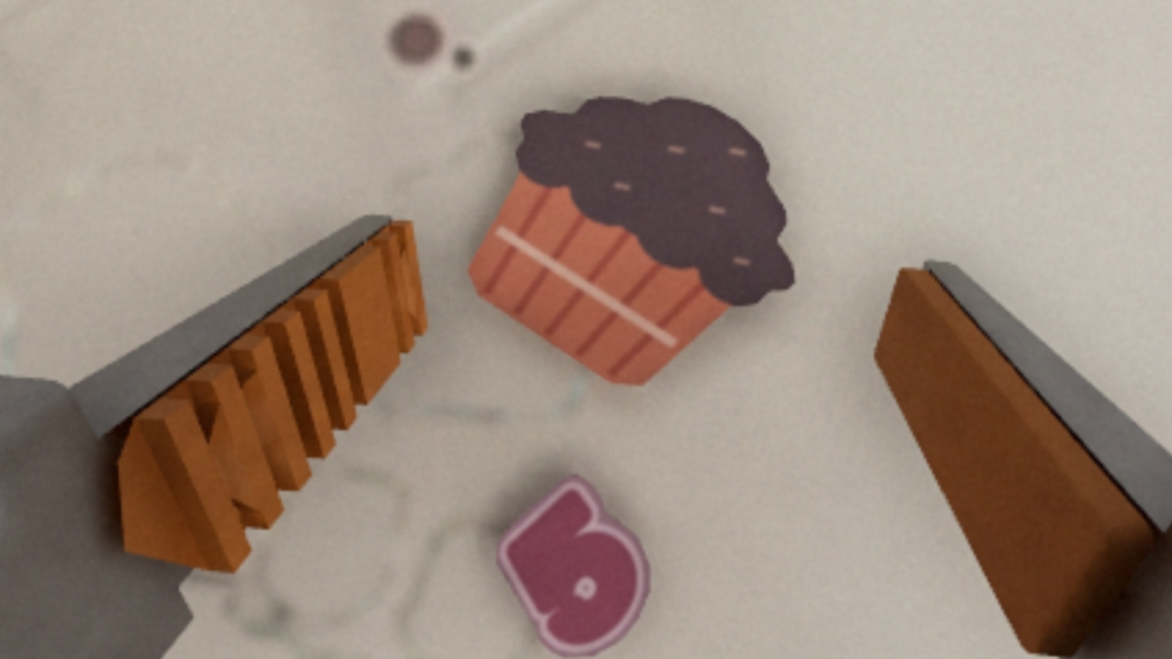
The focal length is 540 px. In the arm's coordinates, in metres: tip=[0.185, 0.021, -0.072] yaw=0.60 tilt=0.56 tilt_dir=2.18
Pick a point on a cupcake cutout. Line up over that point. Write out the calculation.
Cupcake cutout: pixel (693, 216)
Where the gripper would land: (655, 298)
Error right in the picture ≈ 0.006 m
Error up in the picture ≈ 0.014 m
Picture right, in the arm's axes = (cos(yaw), sin(yaw)) = (cos(0.60), sin(0.60)) = (0.825, 0.565)
Picture up, in the arm's axes = (-sin(yaw), cos(yaw)) = (-0.565, 0.825)
Move = error right × picture right + error up × picture up = 0.006 × (0.825, 0.565) + 0.014 × (-0.565, 0.825) = (-0.003, 0.015) m
Goal = tip + move = (0.185, 0.021) + (-0.003, 0.015) = (0.182, 0.036) m
Length of the move = √((-0.003)² + 0.015²) = 0.015 m
Already lined up (within 0.02 m)? 0.015 < 0.02, so yes
